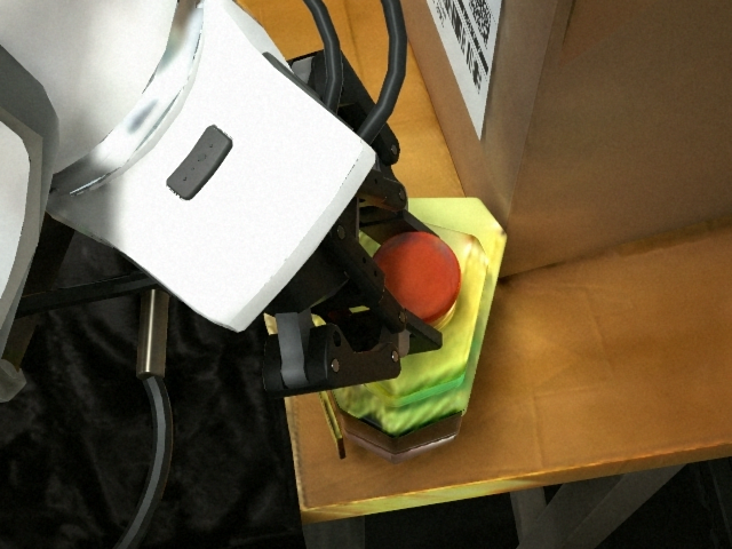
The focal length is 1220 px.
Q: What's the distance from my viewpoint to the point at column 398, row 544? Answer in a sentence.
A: The camera is 144.3 centimeters from the point at column 398, row 544.
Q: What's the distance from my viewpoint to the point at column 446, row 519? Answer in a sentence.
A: The camera is 144.1 centimeters from the point at column 446, row 519.
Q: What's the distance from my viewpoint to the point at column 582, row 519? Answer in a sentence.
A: The camera is 91.2 centimeters from the point at column 582, row 519.
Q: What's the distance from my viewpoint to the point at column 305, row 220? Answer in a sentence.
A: The camera is 31.9 centimeters from the point at column 305, row 220.
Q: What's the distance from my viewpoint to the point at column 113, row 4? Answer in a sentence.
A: The camera is 30.9 centimeters from the point at column 113, row 4.
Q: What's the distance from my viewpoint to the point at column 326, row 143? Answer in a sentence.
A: The camera is 31.7 centimeters from the point at column 326, row 143.
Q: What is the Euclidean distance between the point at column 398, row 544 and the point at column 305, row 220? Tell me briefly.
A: Around 117.4 centimeters.
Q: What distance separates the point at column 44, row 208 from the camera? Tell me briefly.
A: Somewhere near 28.3 centimeters.
